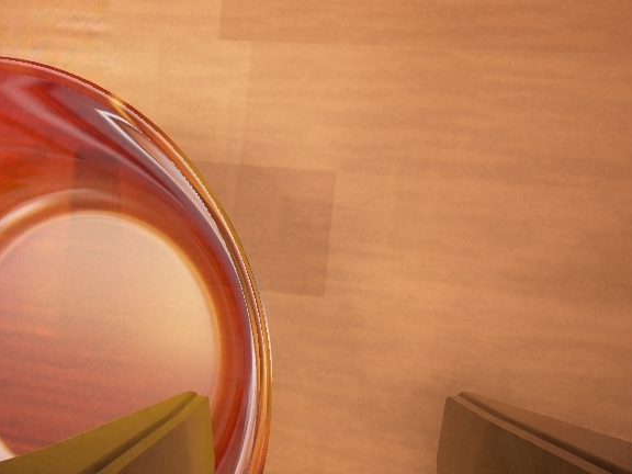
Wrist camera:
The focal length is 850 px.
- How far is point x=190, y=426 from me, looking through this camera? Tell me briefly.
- The z-distance from the camera to point x=190, y=426 is 7.3 cm.
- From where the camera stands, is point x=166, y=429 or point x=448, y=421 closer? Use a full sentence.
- Between point x=166, y=429 and point x=448, y=421, the one more in the foreground is point x=166, y=429.
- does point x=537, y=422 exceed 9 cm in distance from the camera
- No
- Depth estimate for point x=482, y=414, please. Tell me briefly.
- Point x=482, y=414 lies at roughly 7.3 cm from the camera.
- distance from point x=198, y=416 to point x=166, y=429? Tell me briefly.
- Point x=198, y=416 and point x=166, y=429 sit about 1.5 cm from each other.
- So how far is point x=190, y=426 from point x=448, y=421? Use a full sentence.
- The segment joining point x=190, y=426 and point x=448, y=421 has a length of 2.9 cm.
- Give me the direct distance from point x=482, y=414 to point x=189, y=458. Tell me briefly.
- From point x=482, y=414 to point x=189, y=458 it is 2.5 cm.
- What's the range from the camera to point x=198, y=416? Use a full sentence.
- The distance between the camera and point x=198, y=416 comes out to 7.8 cm.
